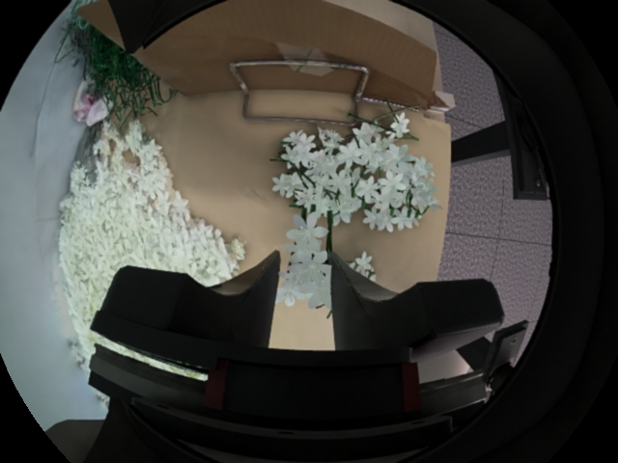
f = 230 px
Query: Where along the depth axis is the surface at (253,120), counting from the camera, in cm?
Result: 25.5
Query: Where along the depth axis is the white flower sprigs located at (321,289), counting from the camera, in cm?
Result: 14.0
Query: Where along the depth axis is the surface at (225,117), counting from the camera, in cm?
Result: 25.9
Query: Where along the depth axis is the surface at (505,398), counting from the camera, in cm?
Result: 0.8
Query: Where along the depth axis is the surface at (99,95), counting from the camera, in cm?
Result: 23.0
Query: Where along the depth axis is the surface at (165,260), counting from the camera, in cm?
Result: 24.9
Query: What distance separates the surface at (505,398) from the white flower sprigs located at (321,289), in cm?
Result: 13.5
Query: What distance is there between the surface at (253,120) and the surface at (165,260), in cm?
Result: 20.8
